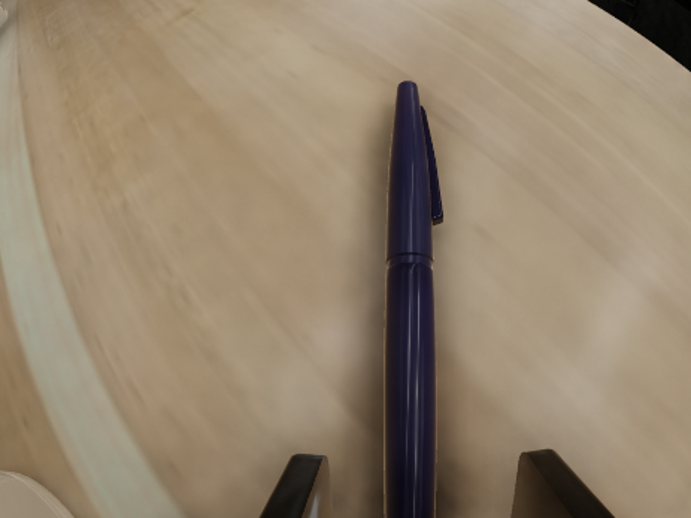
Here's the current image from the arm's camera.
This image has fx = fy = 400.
Is the dark marker at (x=414, y=400) positioned less than 2 inches from the arm's fingertips? Reply YES or NO.
YES
How far left/right, up/down and in/out from the fingertips is pixel (x=152, y=317) (inches)? Just the number. Count left and up and forward as positive.
2.9, 1.2, 1.0
So if I just push forward from here, do I pass within 1.4 inches of pixel (x=608, y=338)? Reply YES or NO.
NO
Side of pixel (x=643, y=405) with respect to the end effector: left or right?
right
I need the approach-axis distance from the fingertips to pixel (x=643, y=405). [inches] Just the number.
0.7
